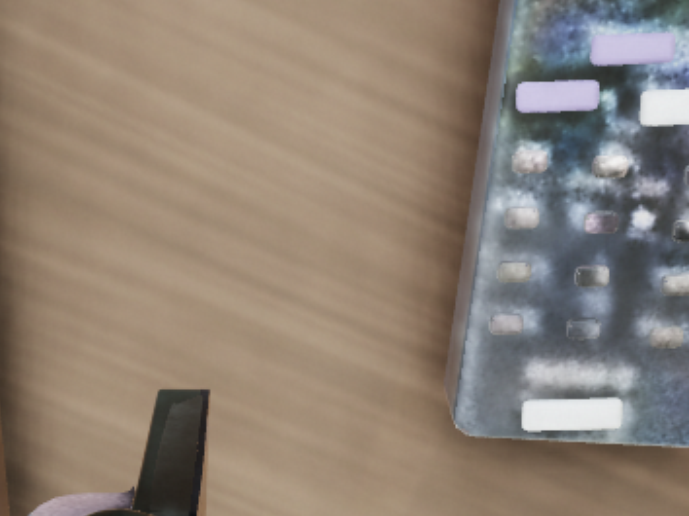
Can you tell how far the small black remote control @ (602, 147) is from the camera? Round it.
About 19 cm.
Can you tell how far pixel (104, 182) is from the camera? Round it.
About 20 cm.
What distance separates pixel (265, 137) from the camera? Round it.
About 20 cm.
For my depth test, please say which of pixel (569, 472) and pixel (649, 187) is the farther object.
Pixel (569, 472).
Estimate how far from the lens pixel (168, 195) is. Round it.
About 21 cm.
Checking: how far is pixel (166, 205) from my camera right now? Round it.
About 21 cm.
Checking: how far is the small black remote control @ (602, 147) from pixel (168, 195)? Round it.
About 7 cm.
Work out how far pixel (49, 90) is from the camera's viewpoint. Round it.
About 20 cm.
